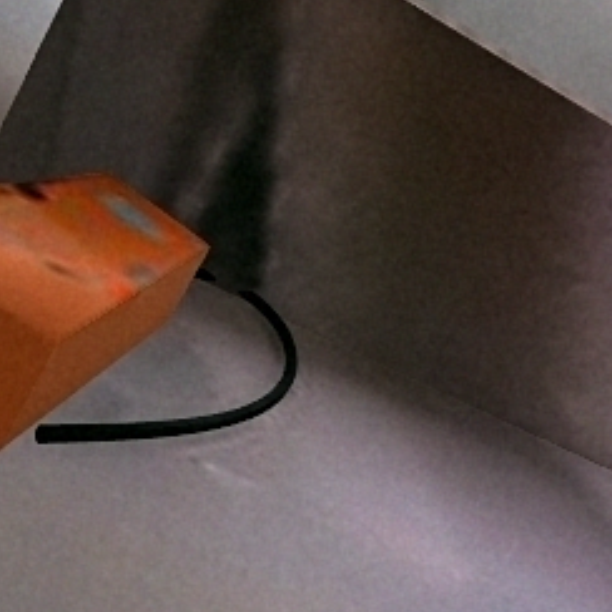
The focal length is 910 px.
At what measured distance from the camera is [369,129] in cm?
54.2

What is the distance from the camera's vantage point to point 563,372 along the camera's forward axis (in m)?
0.63

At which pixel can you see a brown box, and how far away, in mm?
[432, 269], 587 mm

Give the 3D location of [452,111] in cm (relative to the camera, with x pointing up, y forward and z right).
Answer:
(11.8, 54.0, 8.9)

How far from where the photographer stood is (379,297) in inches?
23.38

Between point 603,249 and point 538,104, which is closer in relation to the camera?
point 538,104

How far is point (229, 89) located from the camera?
52.7 cm

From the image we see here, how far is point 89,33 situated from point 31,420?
23.9 cm

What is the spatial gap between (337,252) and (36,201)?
209mm

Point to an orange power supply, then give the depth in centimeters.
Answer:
[86, 257], 40.7 centimeters

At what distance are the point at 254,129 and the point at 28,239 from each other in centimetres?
18.6

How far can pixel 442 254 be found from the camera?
0.58 m

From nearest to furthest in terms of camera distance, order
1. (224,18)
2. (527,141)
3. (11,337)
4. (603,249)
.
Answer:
(11,337)
(224,18)
(527,141)
(603,249)

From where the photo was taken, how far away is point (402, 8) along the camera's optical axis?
510mm

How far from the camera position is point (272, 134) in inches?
21.27

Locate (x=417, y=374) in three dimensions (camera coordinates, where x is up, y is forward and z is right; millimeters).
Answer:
(-47, 622, 76)

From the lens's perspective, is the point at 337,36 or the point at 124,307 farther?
the point at 337,36

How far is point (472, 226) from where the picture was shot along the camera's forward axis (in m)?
0.57

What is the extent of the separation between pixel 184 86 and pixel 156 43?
0.03 m
